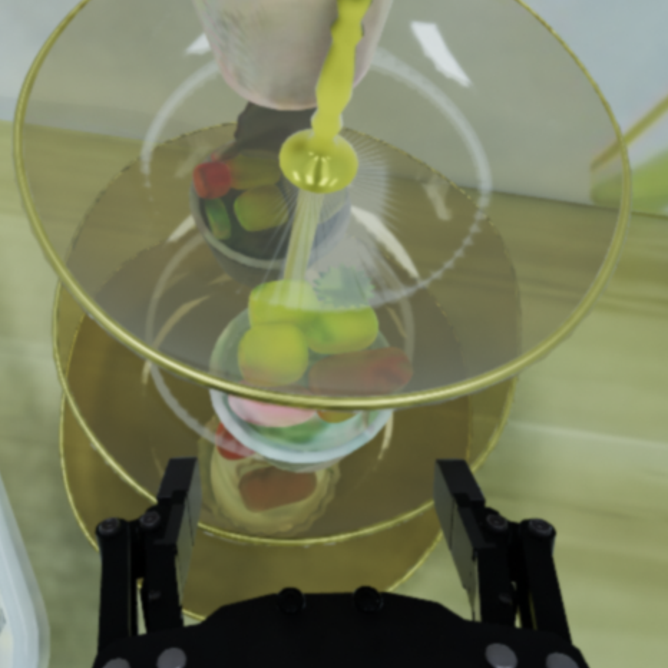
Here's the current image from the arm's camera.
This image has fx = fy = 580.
Query: Need depth of point 228,531 from the camera.
Result: 19.3 centimeters
Query: How far is point 634,363 from where the picture was taken?
Result: 41.5 centimeters
Query: How far is point 263,73 from me, looking through this camera?
Result: 15.4 centimeters
